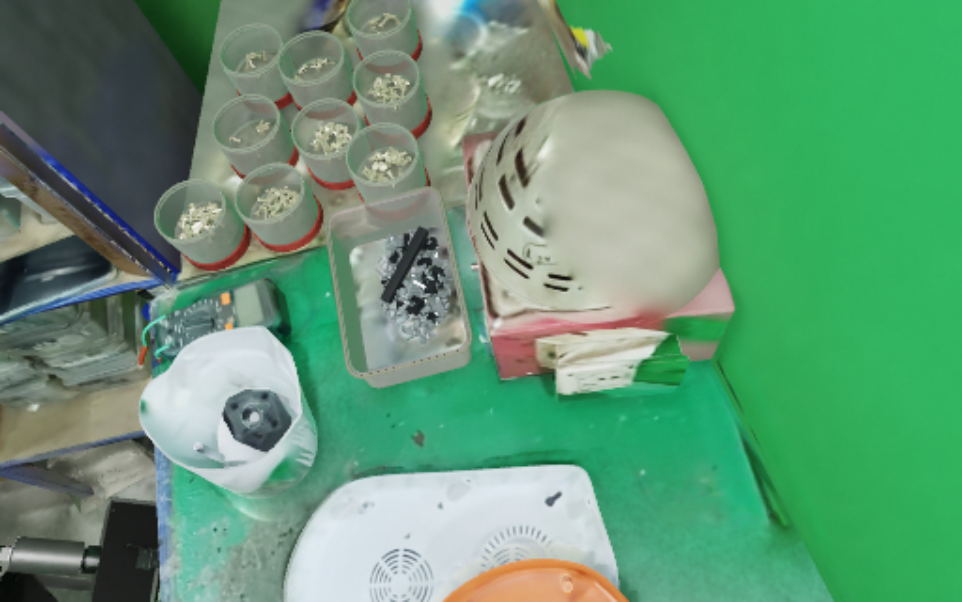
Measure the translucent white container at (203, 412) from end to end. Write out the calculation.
Physical size: about 16.7 cm
Opposite edges: (178, 354), (302, 478)
Apparent size = sqrt((302 - 178)^2 + (478 - 354)^2) = 175 px
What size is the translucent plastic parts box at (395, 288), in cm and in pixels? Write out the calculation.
Physical size: about 19.1 cm
Opposite edges: (376, 199), (415, 379)
Apparent size = sqrt((415 - 376)^2 + (379 - 199)^2) = 184 px
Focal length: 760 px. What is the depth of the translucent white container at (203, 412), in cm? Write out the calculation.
Distance = focal length * physical size / apparent size = 760 * 16.7 / 175 = 72.5 cm
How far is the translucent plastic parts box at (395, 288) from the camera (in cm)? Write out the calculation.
Distance = focal length * physical size / apparent size = 760 * 19.1 / 184 = 78.9 cm
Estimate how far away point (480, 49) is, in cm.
91.0
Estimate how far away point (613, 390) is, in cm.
70.6
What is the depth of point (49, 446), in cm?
124.6
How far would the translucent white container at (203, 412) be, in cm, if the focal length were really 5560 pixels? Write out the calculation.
Distance = focal length * physical size / apparent size = 5560 * 16.7 / 175 = 530.6 cm
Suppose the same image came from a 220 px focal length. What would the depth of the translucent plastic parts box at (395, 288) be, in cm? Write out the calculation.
Distance = focal length * physical size / apparent size = 220 * 19.1 / 184 = 22.8 cm
